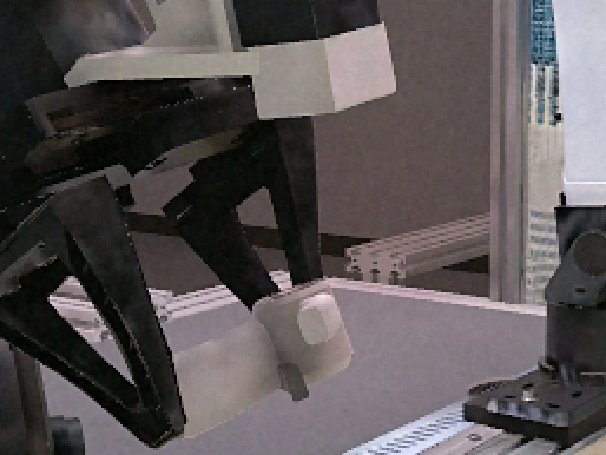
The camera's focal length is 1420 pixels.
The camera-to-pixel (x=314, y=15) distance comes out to 14.7 inches.
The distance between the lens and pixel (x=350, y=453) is 39.3 inches.
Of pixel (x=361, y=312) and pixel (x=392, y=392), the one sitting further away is pixel (x=361, y=312).
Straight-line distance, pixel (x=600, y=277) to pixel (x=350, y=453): 8.9 inches.
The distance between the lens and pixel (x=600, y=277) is 41.0 inches.
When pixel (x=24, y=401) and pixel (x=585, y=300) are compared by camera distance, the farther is pixel (x=585, y=300).
